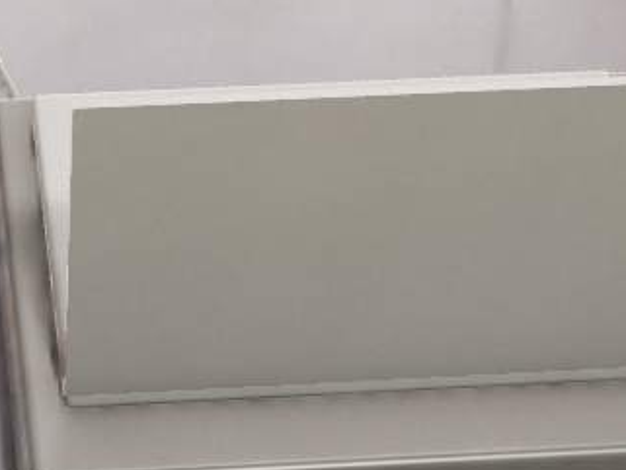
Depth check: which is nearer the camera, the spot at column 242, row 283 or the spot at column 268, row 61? spot at column 242, row 283
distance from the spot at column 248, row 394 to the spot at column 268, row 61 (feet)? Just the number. 1.4
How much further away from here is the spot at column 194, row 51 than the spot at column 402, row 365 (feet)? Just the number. 1.3
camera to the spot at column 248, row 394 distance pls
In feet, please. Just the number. 7.4
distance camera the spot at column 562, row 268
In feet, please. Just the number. 7.2
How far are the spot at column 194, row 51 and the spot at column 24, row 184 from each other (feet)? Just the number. 0.9
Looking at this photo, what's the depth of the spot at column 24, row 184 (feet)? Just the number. 7.9
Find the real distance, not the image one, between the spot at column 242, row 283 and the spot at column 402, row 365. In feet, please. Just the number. 0.4
